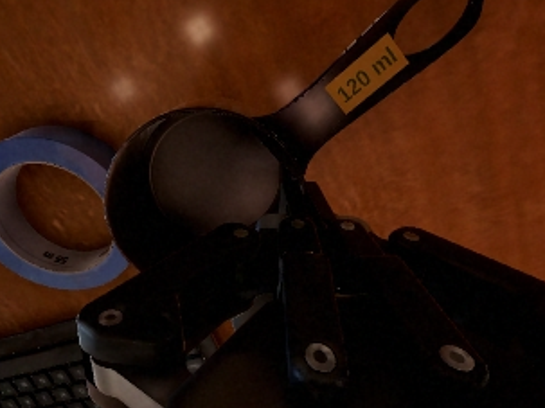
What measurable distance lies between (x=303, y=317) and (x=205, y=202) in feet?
0.408

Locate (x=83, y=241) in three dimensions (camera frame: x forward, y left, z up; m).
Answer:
(0.275, 0.139, -0.028)

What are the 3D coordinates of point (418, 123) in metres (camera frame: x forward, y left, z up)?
(0.242, -0.083, 0.046)

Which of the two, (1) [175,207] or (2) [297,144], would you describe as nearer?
(2) [297,144]

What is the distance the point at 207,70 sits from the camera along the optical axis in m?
0.227

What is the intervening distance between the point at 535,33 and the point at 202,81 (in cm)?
17.6

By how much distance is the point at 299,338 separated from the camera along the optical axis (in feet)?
0.247

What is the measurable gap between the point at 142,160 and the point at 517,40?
203 millimetres

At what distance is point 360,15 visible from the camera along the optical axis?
0.712 ft

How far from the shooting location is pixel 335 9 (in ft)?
0.707

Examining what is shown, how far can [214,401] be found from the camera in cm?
6.9

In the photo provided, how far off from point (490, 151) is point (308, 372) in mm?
227

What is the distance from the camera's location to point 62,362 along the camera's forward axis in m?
0.305

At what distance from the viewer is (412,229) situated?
0.423ft

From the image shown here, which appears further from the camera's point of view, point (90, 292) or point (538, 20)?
point (90, 292)

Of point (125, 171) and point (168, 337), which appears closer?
point (168, 337)

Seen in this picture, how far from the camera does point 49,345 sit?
0.994 feet
